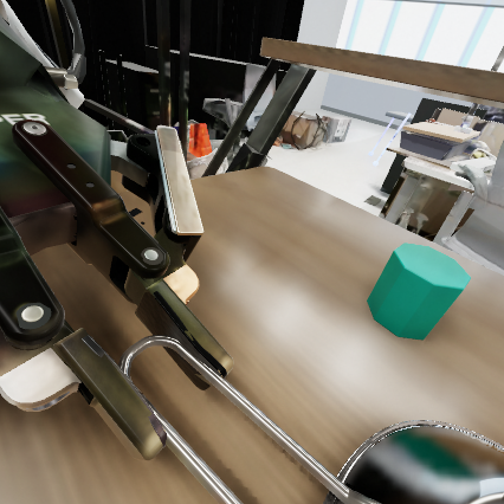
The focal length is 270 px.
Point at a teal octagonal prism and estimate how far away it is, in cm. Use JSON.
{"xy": [399, 297], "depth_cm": 14.4}
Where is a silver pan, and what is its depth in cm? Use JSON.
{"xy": [406, 478], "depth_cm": 7.3}
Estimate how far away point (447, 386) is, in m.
0.132
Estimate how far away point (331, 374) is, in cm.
12.7
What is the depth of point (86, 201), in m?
0.084
